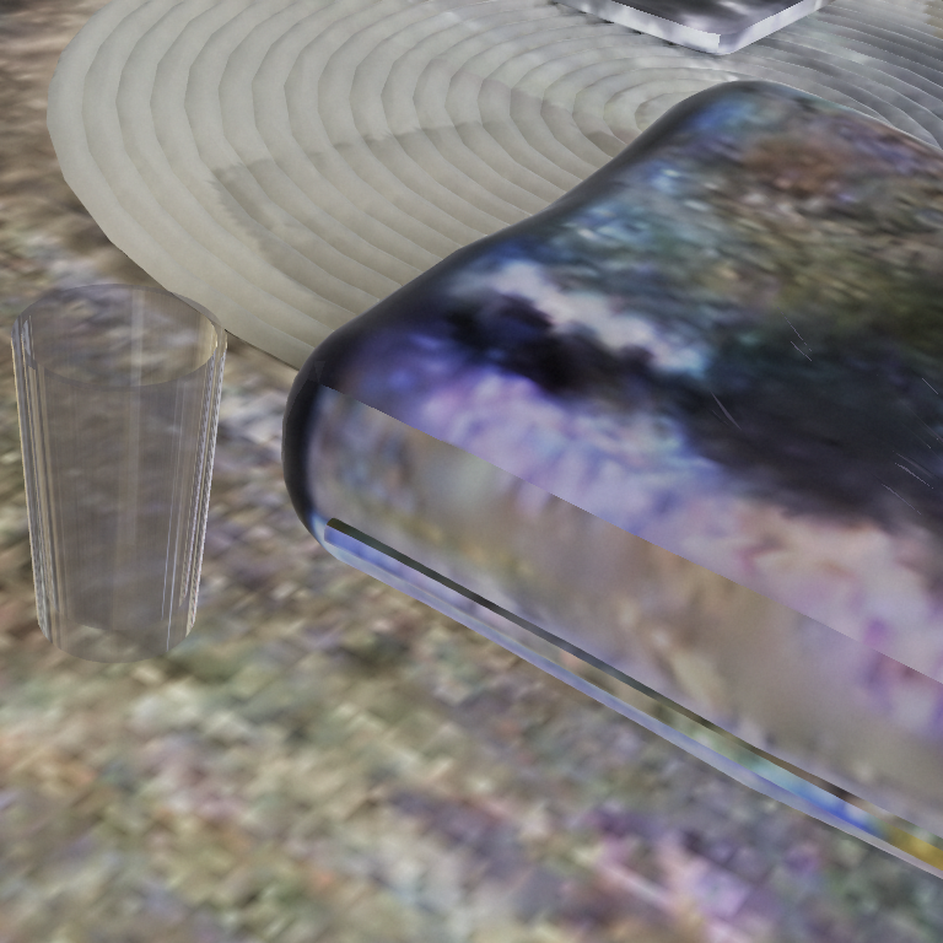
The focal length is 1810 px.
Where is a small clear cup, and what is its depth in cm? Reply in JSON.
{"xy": [124, 571], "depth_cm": 28.0}
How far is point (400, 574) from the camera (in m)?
0.288
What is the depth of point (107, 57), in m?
0.488
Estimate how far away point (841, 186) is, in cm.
35.6
